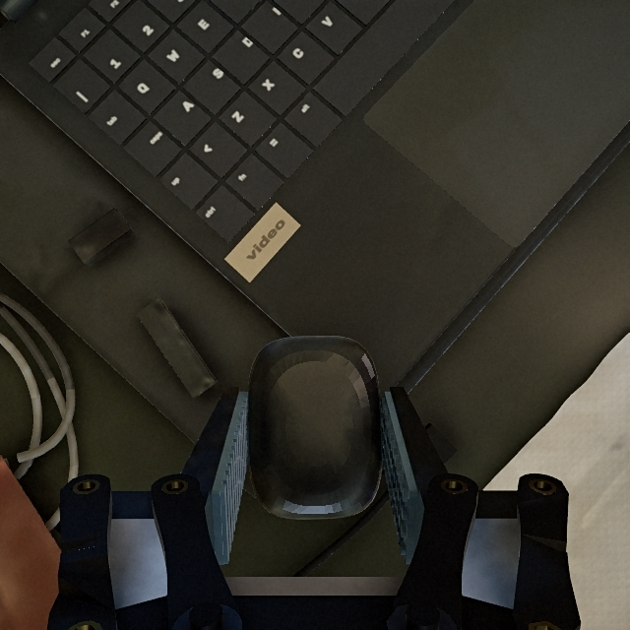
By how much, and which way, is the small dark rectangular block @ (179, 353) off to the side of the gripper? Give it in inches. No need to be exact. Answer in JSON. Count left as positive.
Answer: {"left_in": 2}
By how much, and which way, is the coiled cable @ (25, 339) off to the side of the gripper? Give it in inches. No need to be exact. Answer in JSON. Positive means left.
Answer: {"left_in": 5}
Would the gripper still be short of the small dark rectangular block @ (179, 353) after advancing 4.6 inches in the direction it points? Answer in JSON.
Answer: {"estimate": false}
